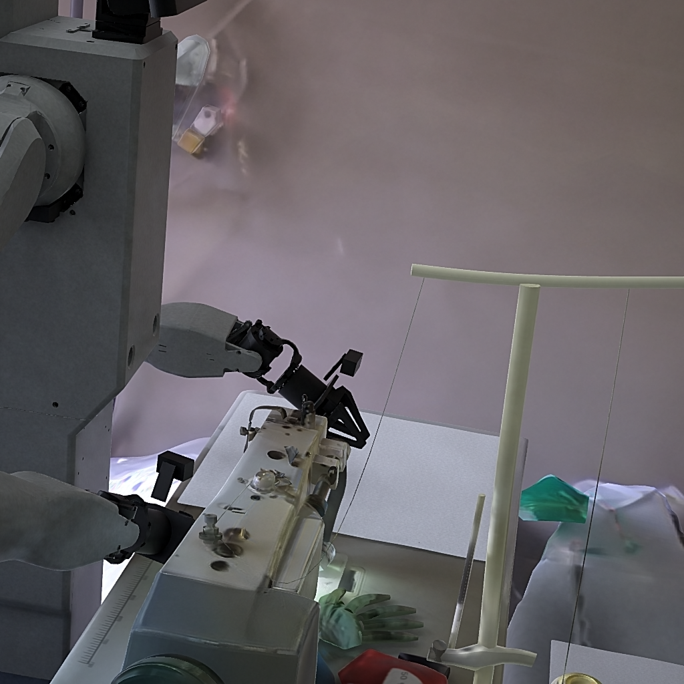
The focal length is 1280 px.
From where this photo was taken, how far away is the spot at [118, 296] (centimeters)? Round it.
156
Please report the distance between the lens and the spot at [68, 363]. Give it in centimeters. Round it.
160
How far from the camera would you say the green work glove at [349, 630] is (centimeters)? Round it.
164
